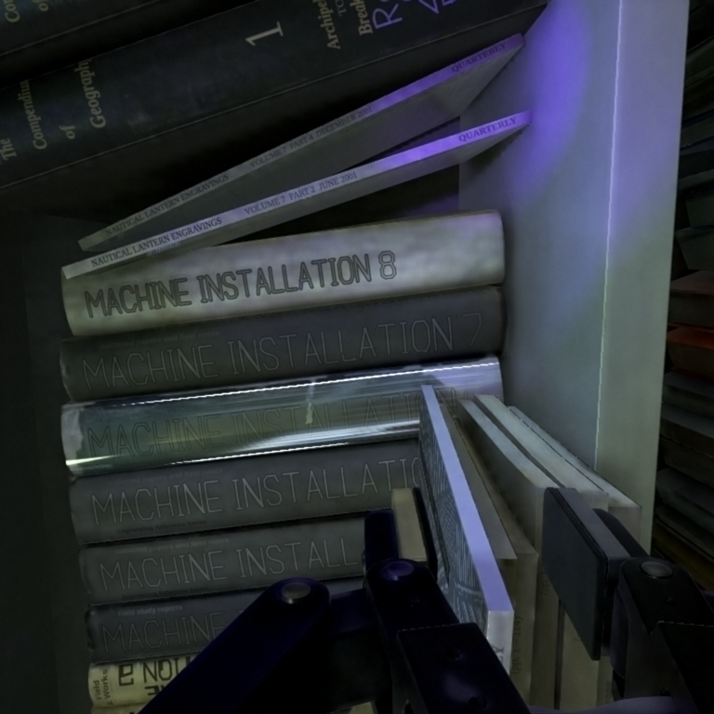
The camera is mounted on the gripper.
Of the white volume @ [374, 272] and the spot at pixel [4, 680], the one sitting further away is the spot at pixel [4, 680].
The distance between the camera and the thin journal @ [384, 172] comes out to 32 cm.
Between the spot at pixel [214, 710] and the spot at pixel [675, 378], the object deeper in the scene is the spot at pixel [675, 378].
